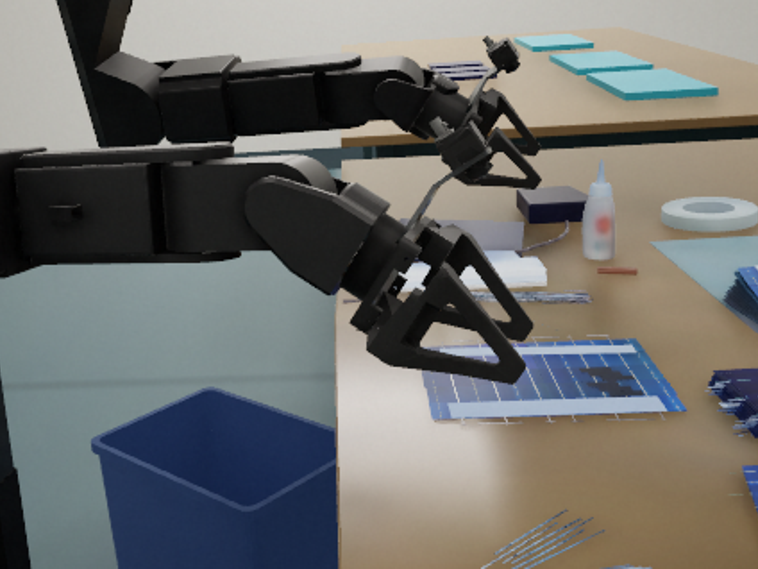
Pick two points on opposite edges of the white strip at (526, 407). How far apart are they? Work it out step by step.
Physical size ~ 18.0 cm
Edges: (450, 410), (662, 403)
Size in pixels = sqrt((662 - 450)**2 + (410 - 403)**2) = 212 px
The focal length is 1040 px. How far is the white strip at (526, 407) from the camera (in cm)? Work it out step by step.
Depth = focal length * physical size / size in pixels = 1040 * 18.0 / 212 = 88.3 cm
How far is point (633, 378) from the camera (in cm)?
94.8
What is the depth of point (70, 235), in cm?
71.1
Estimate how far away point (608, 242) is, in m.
1.294
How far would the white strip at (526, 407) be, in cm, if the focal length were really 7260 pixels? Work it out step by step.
Depth = focal length * physical size / size in pixels = 7260 * 18.0 / 212 = 616.4 cm
